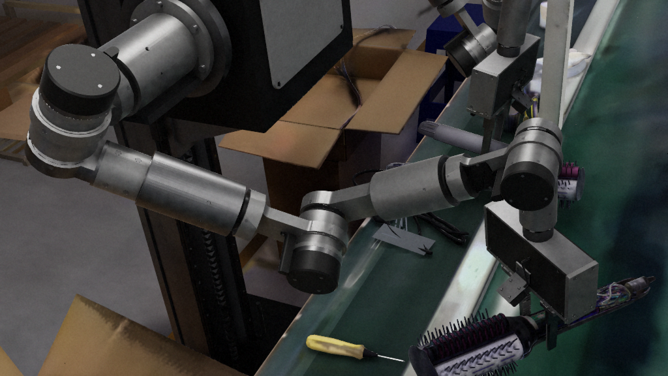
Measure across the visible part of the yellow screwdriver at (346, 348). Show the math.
Actual size ≈ 14.7 cm
Edge pixels: (306, 340), (403, 360)
Size in pixels = sqrt((403 - 306)^2 + (360 - 340)^2) = 99 px
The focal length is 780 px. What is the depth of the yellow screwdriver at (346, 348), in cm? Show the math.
Depth = focal length * actual size / size in pixels = 780 * 14.7 / 99 = 115.8 cm
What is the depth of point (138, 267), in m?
2.546
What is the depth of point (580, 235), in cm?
134.8
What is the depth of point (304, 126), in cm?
213.0
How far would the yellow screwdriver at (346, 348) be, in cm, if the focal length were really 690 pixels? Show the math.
Depth = focal length * actual size / size in pixels = 690 * 14.7 / 99 = 102.5 cm
